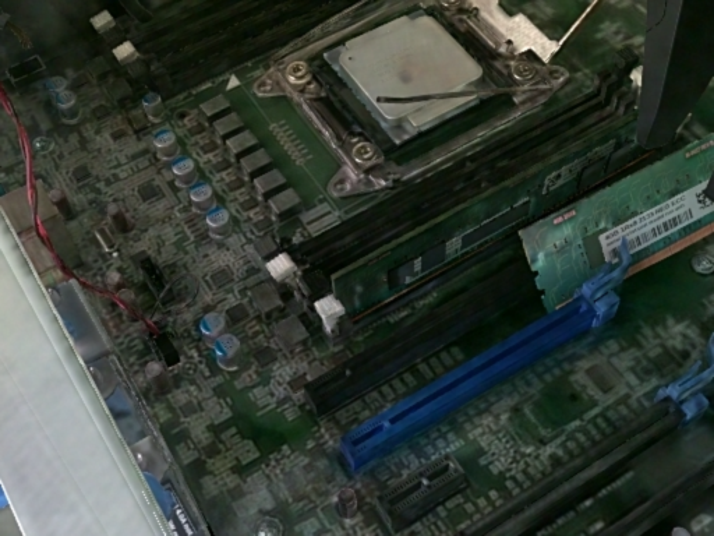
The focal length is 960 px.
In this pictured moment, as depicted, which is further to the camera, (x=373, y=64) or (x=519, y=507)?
(x=373, y=64)

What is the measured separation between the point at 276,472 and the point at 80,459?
0.522 ft

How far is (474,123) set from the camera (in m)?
0.35

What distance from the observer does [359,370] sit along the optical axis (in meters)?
0.29

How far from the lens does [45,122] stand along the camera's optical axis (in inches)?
14.16

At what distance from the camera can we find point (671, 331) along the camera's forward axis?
0.995 ft

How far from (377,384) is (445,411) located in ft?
0.08

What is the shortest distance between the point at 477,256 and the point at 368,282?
0.140 feet

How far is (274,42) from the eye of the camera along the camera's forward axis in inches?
14.72

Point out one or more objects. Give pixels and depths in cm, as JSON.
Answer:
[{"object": "ram stick", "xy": [562, 179], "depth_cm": 31.4}]

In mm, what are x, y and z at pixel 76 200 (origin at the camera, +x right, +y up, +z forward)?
(-99, 24, 340)

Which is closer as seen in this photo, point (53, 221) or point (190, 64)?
point (53, 221)

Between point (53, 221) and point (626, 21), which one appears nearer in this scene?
point (53, 221)

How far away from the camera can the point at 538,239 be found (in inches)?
11.82

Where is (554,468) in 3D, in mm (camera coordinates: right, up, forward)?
(58, -58, 281)

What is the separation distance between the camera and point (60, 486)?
0.13 metres

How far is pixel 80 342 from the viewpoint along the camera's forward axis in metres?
0.19

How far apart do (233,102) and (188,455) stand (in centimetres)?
14.0
